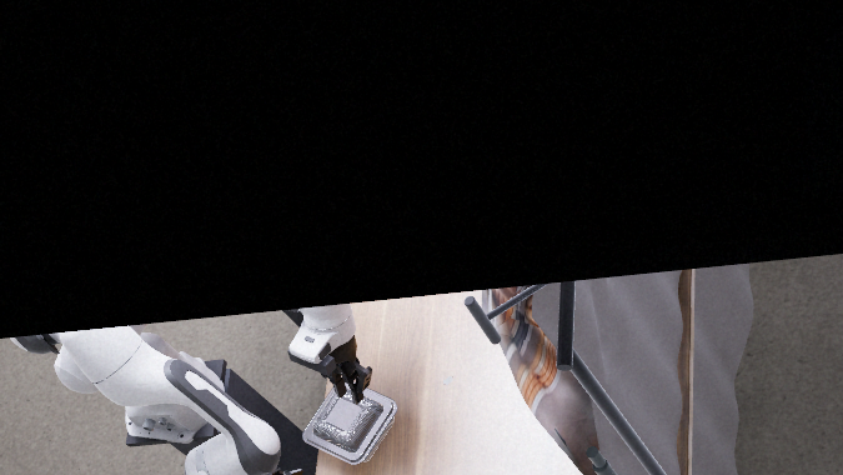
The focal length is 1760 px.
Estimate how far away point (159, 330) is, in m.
4.850
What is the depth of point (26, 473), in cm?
479.1
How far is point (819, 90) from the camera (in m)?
1.507
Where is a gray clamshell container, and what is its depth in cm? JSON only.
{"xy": [342, 434], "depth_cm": 333.7}
